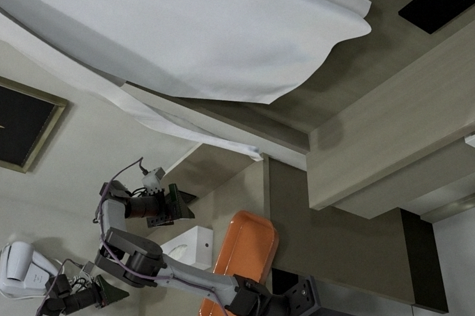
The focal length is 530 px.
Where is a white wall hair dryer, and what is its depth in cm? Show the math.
Location: (24, 252)
Edge pixels: (9, 258), (57, 269)
Size in pixels = sqrt((57 - 9)**2 + (269 - 258)**2) = 49 px
Physical size ~ 16.6 cm
Depth = focal length * physical size / size in pixels = 530 * 16.6 / 49 = 179.6 cm
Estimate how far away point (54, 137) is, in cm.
157.4
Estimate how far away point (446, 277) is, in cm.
182.8
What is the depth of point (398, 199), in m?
1.359
